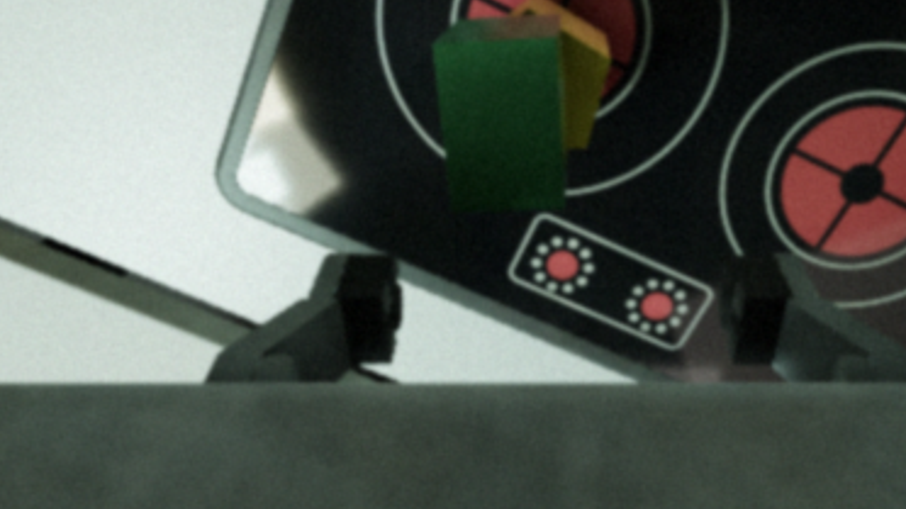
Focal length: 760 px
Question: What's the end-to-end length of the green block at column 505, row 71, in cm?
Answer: About 4.7cm

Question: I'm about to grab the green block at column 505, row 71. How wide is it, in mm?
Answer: About 27mm

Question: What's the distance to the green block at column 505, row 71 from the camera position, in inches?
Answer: About 6.4in

